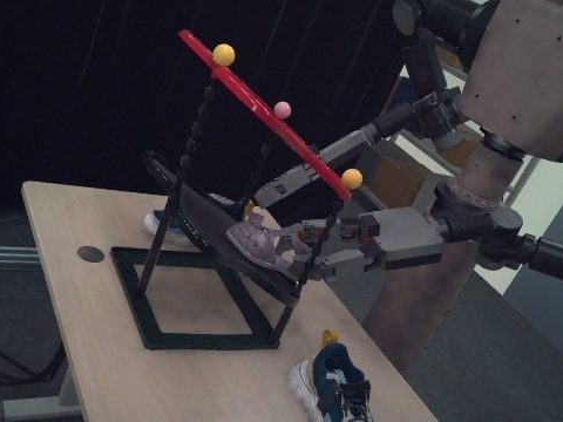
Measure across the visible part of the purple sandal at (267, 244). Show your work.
Real size ~ 6.7 cm
Opposite edges: (258, 264), (274, 229)
Apparent size = sqrt((274 - 258)**2 + (264 - 229)**2) = 38 px
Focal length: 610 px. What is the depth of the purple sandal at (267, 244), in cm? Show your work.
Distance from the camera = focal length * real size / apparent size = 610 * 6.7 / 38 = 107.6 cm
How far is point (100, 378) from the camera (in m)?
0.860
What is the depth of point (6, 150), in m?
2.034
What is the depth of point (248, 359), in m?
1.017
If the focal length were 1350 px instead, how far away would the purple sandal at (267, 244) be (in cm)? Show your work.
Distance from the camera = focal length * real size / apparent size = 1350 * 6.7 / 38 = 238.0 cm
